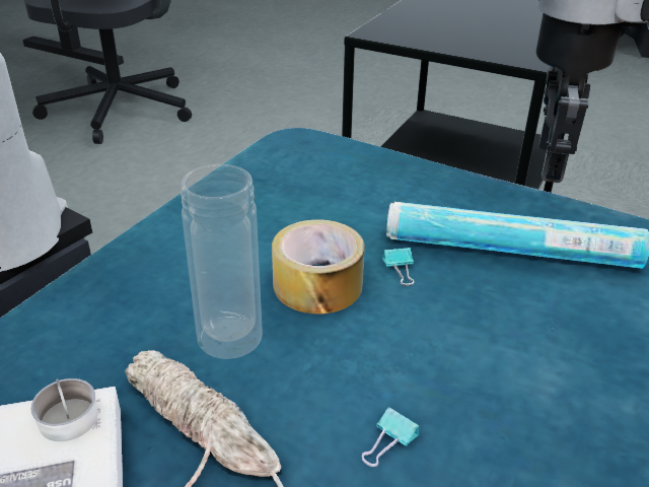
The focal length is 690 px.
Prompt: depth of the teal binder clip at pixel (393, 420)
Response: It's about 60.2 cm away.

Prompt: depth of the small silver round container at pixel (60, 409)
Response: It's about 57.3 cm away.

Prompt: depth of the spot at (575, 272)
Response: It's about 80.3 cm away.

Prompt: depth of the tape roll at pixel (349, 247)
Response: It's about 76.5 cm away.

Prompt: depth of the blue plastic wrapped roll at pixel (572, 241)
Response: It's about 79.4 cm away.

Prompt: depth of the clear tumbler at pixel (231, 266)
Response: It's about 61.1 cm away.

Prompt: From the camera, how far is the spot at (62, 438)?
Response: Roughly 55.1 cm.

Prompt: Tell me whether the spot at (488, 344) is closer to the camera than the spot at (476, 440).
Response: No

